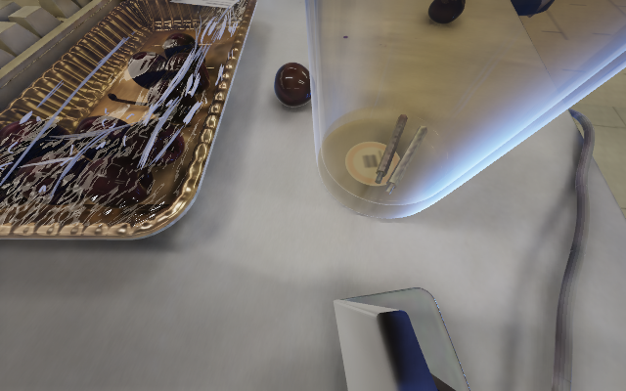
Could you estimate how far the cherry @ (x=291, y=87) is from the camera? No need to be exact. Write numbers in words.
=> Thirteen centimetres
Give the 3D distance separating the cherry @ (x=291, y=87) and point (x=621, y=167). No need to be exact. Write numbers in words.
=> One hundred seventy-eight centimetres
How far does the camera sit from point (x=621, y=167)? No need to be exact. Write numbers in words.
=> Ninety-seven centimetres
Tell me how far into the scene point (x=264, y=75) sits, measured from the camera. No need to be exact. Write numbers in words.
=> Sixteen centimetres
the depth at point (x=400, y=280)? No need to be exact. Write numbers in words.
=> Nine centimetres
